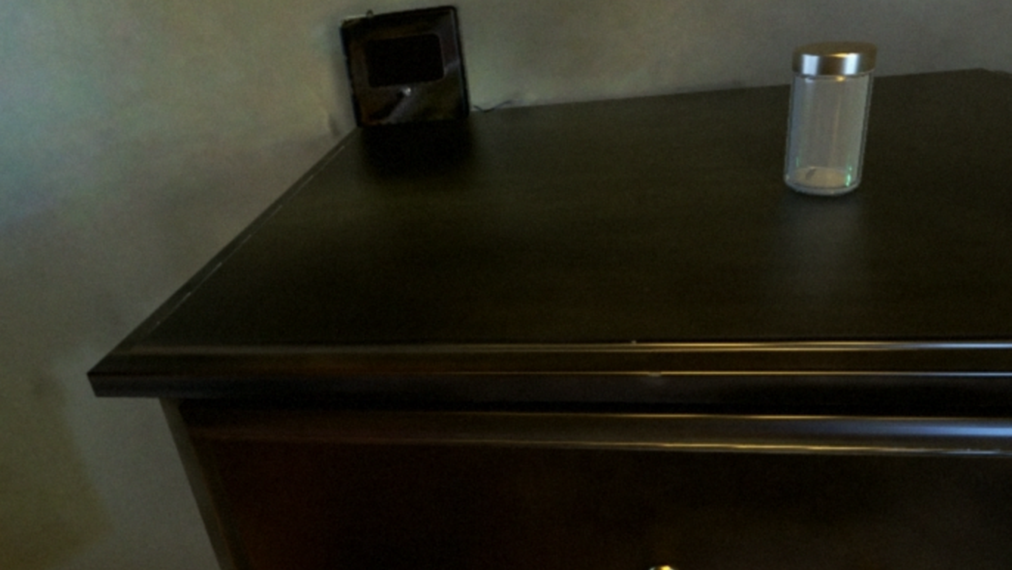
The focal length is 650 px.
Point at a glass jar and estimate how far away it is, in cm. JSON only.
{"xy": [828, 158], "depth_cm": 40.1}
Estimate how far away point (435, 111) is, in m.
0.72
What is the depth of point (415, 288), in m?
0.37
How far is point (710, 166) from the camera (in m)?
0.49
